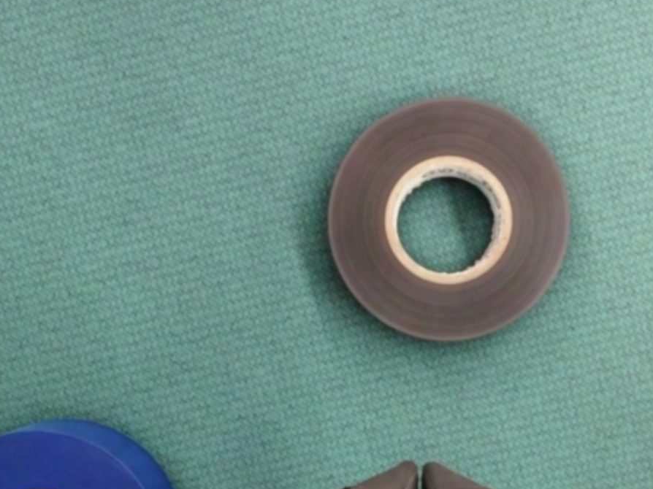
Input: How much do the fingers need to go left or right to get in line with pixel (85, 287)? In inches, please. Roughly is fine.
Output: Left: 4 inches
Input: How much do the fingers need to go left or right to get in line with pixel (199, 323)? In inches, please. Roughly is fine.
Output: Left: 3 inches
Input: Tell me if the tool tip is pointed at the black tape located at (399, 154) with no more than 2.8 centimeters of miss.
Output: Nope
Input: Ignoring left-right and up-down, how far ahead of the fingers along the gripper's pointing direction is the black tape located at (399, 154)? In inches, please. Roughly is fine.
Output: 3 inches
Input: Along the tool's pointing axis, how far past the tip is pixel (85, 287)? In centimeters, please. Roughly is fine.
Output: 8 centimeters
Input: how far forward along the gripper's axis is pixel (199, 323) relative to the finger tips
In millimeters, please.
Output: 74 millimeters
